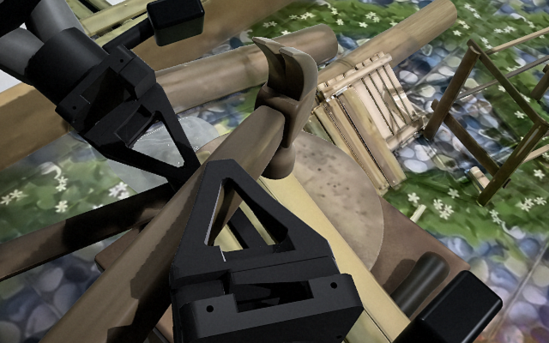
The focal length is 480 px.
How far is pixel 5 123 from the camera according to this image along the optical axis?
2.597 feet

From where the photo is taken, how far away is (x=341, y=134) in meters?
0.900

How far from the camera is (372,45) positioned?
3.419 feet

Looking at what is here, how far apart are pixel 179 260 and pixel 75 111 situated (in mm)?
180

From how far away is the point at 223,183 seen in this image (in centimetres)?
23.8

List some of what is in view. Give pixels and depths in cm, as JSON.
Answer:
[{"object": "thick pole", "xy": [401, 33], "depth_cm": 108.5}, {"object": "pale offcut", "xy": [481, 180], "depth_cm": 94.4}]

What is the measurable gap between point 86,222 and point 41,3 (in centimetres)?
16.3

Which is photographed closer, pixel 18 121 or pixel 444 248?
pixel 444 248

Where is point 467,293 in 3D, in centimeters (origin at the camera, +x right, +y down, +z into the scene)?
(8.5, 5.4, 21.2)

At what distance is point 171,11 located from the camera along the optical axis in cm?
37.0

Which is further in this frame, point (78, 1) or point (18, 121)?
point (78, 1)

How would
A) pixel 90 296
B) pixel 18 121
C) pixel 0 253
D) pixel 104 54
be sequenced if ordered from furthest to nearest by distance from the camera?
pixel 18 121 > pixel 104 54 > pixel 0 253 > pixel 90 296

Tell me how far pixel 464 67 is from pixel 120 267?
813 millimetres

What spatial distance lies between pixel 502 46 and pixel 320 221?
69.2cm

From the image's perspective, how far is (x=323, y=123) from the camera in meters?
0.886

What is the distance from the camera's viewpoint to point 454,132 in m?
0.952

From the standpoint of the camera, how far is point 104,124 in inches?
13.78

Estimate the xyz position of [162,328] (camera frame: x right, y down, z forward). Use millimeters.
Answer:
(-83, 116, 354)
